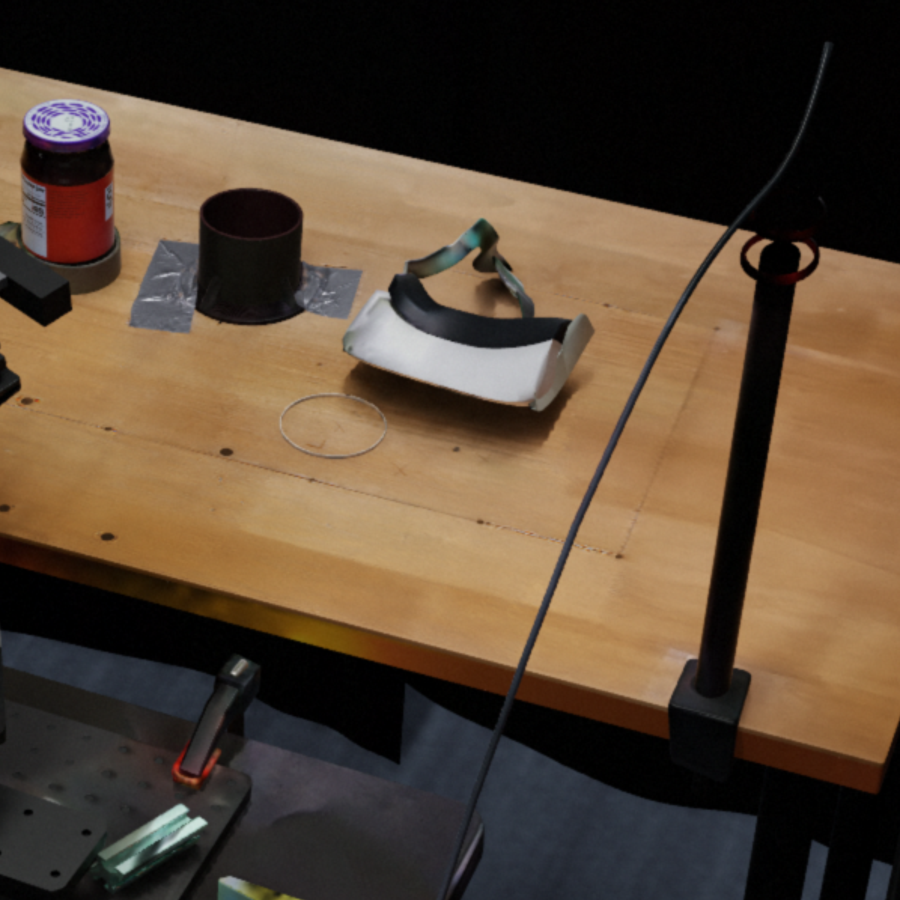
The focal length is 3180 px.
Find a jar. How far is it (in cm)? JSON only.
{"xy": [62, 218], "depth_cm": 243.3}
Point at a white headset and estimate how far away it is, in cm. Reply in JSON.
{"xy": [390, 318], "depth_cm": 235.8}
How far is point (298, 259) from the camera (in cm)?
245.5
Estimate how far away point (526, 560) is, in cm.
222.5
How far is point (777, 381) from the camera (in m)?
1.945
